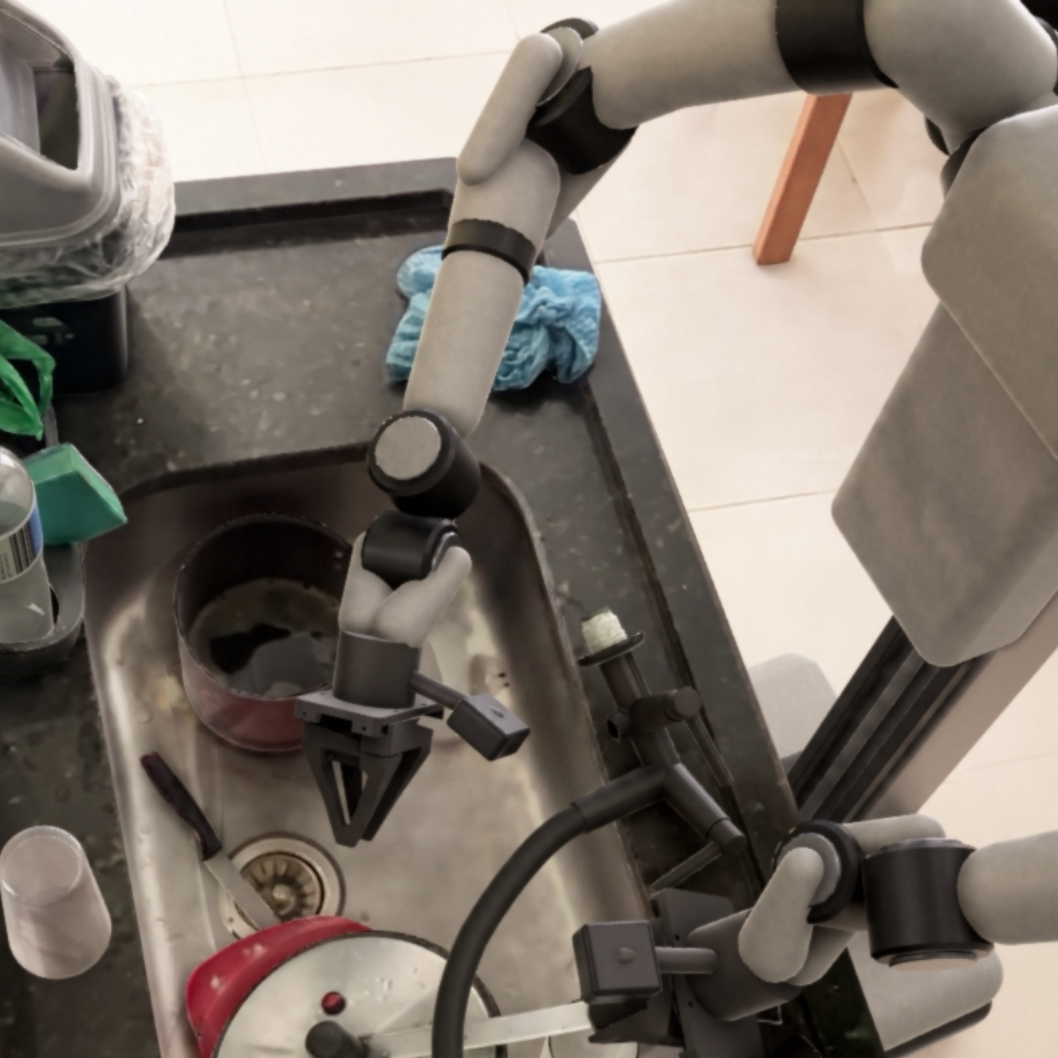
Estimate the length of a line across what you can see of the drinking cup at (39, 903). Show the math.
Actual size ≈ 5.6 cm
Opposite edges: (4, 911), (100, 892)
Size in pixels = √((100 − 4)² + (911 − 892)²) = 98 px
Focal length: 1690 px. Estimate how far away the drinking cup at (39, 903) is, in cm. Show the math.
Distance = focal length × actual size / size in pixels = 1690 × 5.6 / 98 = 96.6 cm
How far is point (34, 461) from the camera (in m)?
1.09
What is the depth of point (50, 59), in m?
1.15
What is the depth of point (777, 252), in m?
2.57
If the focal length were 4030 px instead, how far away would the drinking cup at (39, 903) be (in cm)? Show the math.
Distance = focal length × actual size / size in pixels = 4030 × 5.6 / 98 = 230.3 cm
